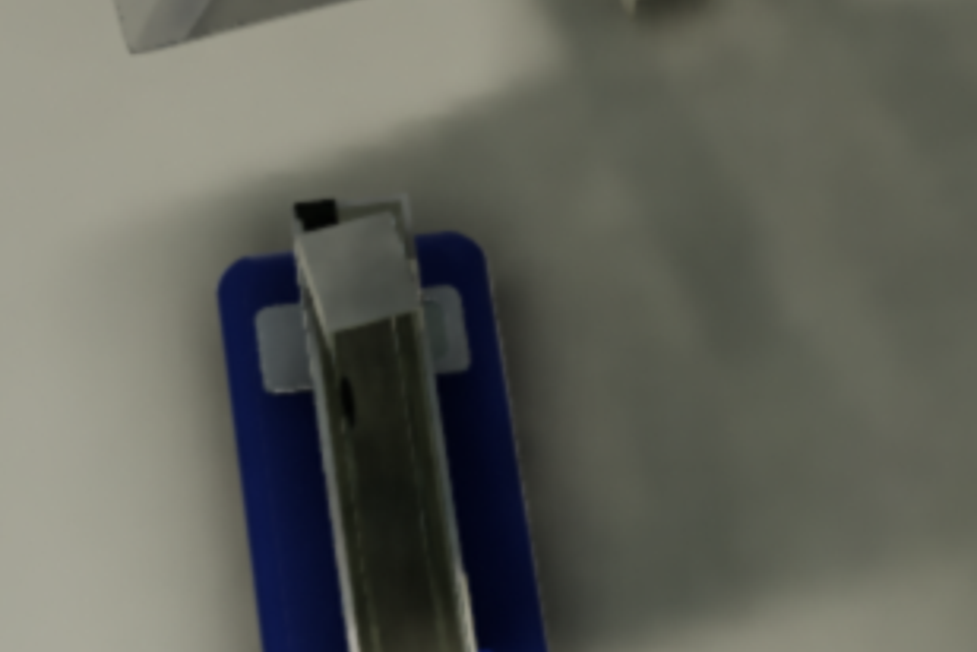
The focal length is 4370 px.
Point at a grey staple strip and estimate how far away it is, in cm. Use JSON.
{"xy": [362, 276], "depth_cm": 53.8}
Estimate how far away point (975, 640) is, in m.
0.560
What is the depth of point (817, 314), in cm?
58.0
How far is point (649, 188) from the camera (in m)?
0.588
